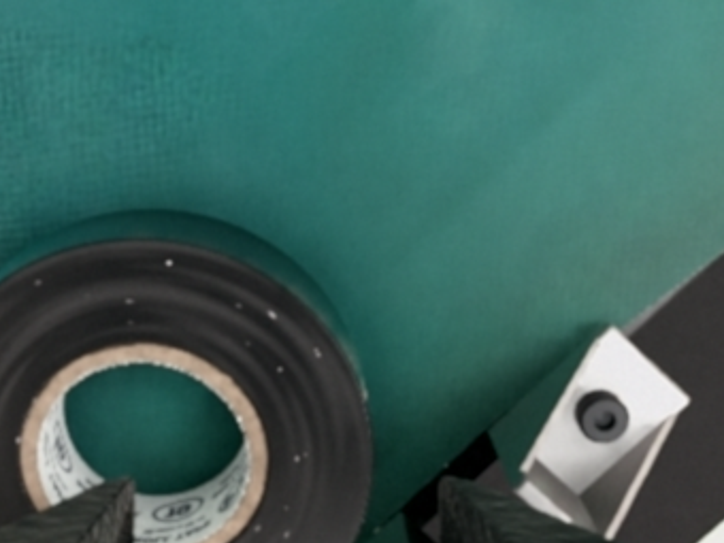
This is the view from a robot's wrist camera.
distance camera pixel 405,171
In millimeters, please.
174 millimeters
Which lies at the greater depth: pixel 128,220 or pixel 682,337?
pixel 682,337
Determine the distance from pixel 682,337 to pixel 358,152. In millimeters, please.
111 millimeters
Depth to pixel 563,73, please. In millimeters, please.
172 millimeters
Straight-line distance, pixel 550,190 to pixel 563,73? In millimeters, please.
19 millimeters
I need to know: is pixel 550,190 over 90 millimeters from the camera? (yes/no)
yes
If I'm looking through this camera, how far away is pixel 535,301? In millimeters, please.
182 millimeters
Estimate the real-world distance between pixel 128,220 and pixel 405,171. In millimeters, please.
44 millimeters
